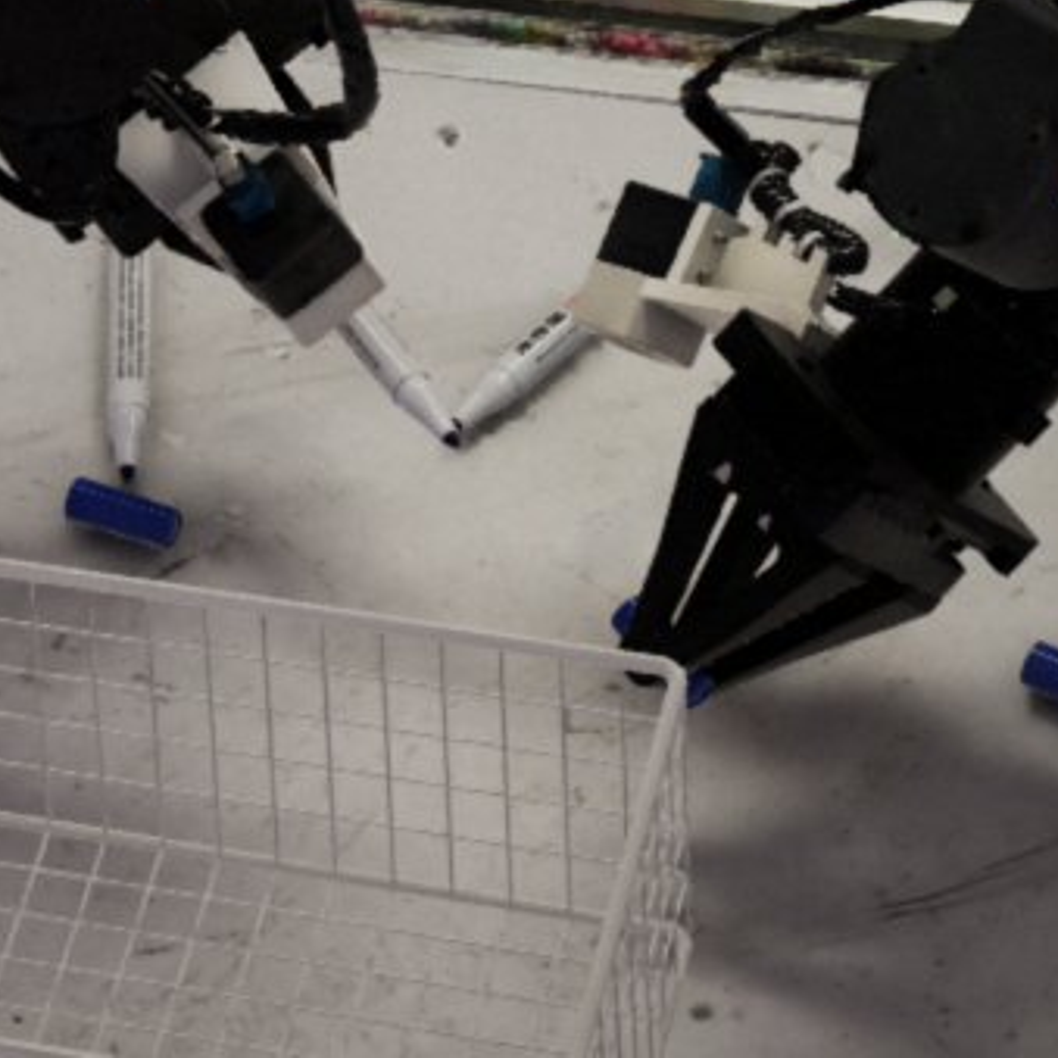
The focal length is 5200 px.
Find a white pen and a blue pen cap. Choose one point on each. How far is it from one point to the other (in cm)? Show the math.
White pen: pixel (500, 388), depth ≈ 160.9 cm
Blue pen cap: pixel (101, 504), depth ≈ 159.3 cm
Difference in the image plane ≈ 12.8 cm
Depth difference = 160.9 − 159.3 = 1.6 cm
Straight-line distance = √(difference in the image plane² + depth difference²) = √(12.8² + 1.6²) = 12.9 cm
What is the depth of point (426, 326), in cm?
164.4
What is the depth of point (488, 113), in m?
1.702
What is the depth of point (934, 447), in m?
1.427
